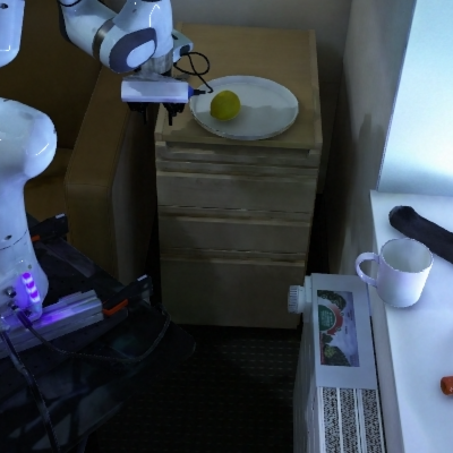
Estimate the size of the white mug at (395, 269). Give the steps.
Physical size ≈ 11.7 cm
Edges: (376, 289), (422, 243)
Apparent size = sqrt((422 - 376)^2 + (289 - 243)^2) = 65 px
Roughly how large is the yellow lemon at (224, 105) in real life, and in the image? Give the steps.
Physical size ≈ 7.3 cm
Edges: (218, 119), (232, 91)
Apparent size = sqrt((232 - 218)^2 + (119 - 91)^2) = 31 px
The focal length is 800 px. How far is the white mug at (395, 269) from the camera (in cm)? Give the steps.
Depth = focal length * physical size / apparent size = 800 * 11.7 / 65 = 144.0 cm
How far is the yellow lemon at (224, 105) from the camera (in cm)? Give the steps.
Depth = focal length * physical size / apparent size = 800 * 7.3 / 31 = 188.4 cm
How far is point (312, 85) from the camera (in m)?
2.058
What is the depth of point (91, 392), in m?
1.298
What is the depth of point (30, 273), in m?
1.297
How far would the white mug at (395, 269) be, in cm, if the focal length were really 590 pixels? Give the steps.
Depth = focal length * physical size / apparent size = 590 * 11.7 / 65 = 106.2 cm
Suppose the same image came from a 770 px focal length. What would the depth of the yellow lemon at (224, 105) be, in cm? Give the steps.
Depth = focal length * physical size / apparent size = 770 * 7.3 / 31 = 181.3 cm
